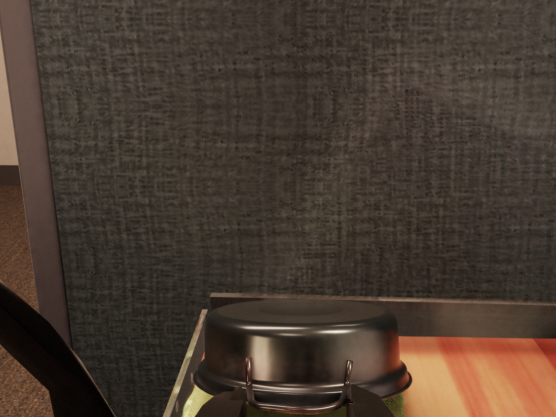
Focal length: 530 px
The distance from the surface at (282, 308) to the surface at (228, 281) is 4 inches.
Between the surface at (205, 372) and the surface at (496, 173), the one more in the foreground is the surface at (205, 372).
Checking the silver metal pot at (254, 340) against the surface at (88, 148), the farther from the camera turns out to be the surface at (88, 148).
The distance between the camera and the surface at (9, 83) comes out to 13 inches.
The distance from the camera to the surface at (228, 281) minus the distance to the surface at (282, 308) comes out to 4 inches.
Looking through the camera, the surface at (109, 232) is about 14 inches away.
The silver metal pot at (254, 340) and the surface at (109, 232) sit about 7 inches from each other.
